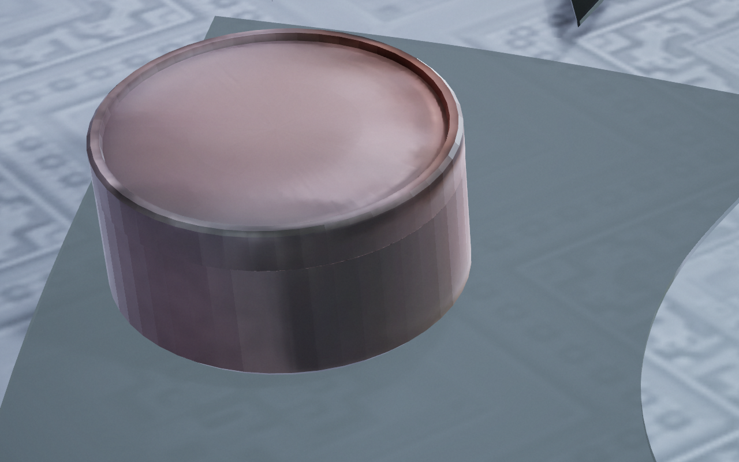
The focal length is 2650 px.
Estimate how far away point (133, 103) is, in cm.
62.6
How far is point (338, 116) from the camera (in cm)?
61.8
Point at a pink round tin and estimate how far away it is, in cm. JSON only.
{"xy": [293, 330], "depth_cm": 59.3}
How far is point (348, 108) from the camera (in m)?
0.621
